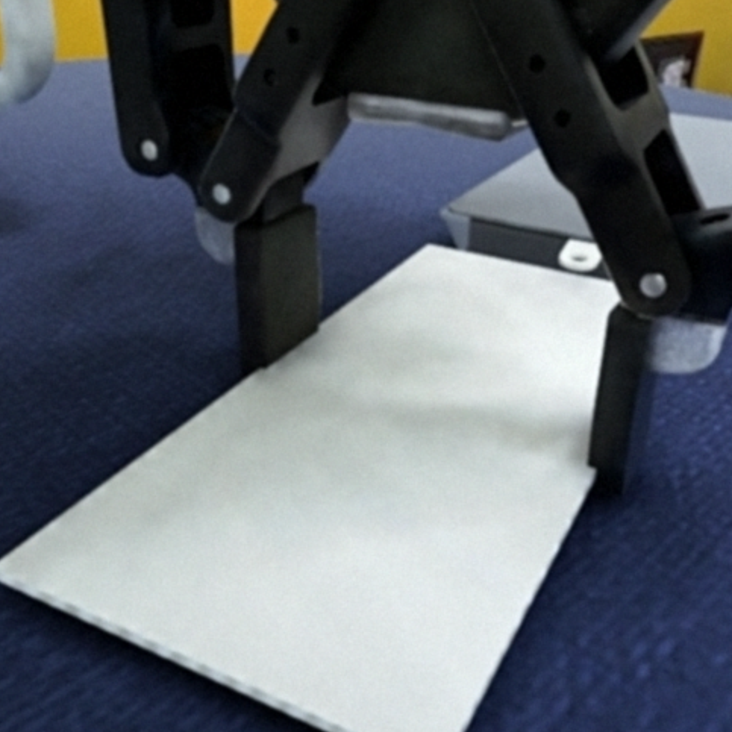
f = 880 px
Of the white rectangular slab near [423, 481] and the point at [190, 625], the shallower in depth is the point at [190, 625].
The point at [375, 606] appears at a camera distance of 0.13 metres.
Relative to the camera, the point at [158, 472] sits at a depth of 0.16 metres.
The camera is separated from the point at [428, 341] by 0.20 metres.
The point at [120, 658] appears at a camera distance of 0.13 metres.
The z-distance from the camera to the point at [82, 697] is 0.13 metres.
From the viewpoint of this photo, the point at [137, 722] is 0.12 metres away.
